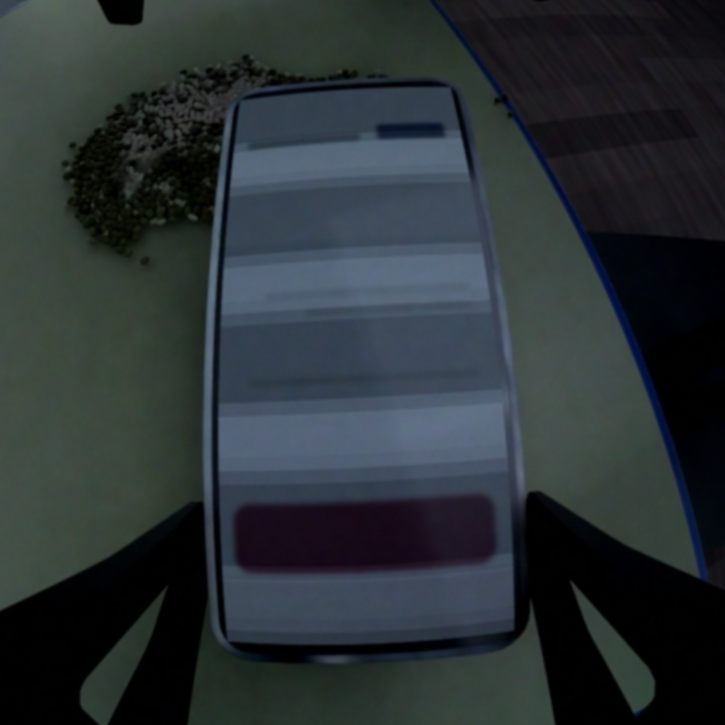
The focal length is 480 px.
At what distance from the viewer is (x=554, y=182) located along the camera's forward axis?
0.723ft

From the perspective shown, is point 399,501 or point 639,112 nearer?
point 399,501

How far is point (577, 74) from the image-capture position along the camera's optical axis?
1230mm

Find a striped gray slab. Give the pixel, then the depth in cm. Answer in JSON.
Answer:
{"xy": [354, 551], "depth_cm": 10.2}

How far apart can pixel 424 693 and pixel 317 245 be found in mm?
175

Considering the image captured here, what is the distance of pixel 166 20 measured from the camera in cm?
26.5

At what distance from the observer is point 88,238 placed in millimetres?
217

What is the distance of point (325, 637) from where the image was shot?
0.097 metres

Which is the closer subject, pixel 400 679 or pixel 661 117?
pixel 400 679

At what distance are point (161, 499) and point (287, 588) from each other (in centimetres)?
11.0

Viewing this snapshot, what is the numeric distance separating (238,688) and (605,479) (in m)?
0.179

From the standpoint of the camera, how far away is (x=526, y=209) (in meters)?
0.216

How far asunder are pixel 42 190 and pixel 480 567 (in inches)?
11.53

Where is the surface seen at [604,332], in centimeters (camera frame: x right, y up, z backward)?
(11.0, 1.4, -20.0)

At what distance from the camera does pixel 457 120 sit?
130 millimetres

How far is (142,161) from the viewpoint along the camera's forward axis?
222mm

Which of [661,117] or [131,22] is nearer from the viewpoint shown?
[131,22]

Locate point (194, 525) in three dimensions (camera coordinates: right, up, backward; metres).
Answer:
(-0.037, -0.036, -0.098)
